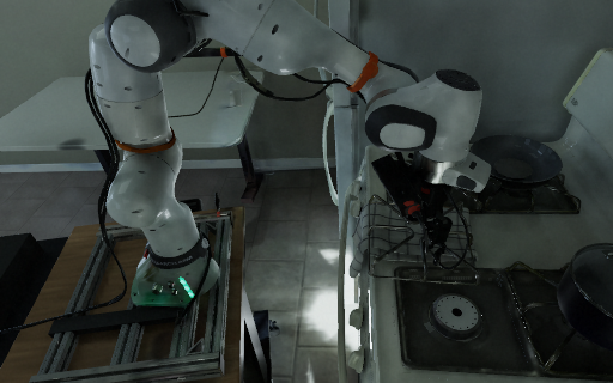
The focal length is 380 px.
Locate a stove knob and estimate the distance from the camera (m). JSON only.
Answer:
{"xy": [357, 359], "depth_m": 0.716}

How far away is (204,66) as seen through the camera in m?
2.295

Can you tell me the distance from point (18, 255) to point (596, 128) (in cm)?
155.9

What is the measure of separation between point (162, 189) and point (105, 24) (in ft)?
1.019

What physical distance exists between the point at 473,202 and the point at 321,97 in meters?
1.564

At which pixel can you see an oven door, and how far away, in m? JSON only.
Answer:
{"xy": [341, 377], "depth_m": 0.771}

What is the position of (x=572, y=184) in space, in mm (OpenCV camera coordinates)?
(674, -17, 969)

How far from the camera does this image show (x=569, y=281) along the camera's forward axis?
0.628m

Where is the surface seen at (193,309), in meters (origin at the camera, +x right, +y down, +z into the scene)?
(-0.279, 0.291, 0.945)

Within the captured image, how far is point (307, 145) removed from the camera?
259.7cm

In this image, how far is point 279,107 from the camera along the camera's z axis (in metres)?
2.429

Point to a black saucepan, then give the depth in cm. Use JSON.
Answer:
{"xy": [583, 320], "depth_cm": 60.5}

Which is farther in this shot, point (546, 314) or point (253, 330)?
point (253, 330)

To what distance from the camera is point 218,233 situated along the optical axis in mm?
1139

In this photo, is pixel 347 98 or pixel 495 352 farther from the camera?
pixel 347 98

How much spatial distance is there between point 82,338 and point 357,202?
778mm

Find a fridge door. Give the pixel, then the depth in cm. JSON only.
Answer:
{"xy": [346, 139], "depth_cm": 119.9}

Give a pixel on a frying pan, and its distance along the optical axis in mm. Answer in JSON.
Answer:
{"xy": [541, 172], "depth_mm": 955}

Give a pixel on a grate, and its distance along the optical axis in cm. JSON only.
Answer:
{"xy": [423, 280], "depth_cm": 73.7}

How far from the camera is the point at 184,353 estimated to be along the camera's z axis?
2.801 feet

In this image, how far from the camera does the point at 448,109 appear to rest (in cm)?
57.6

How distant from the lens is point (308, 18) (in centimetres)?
55.8

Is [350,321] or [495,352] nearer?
[495,352]
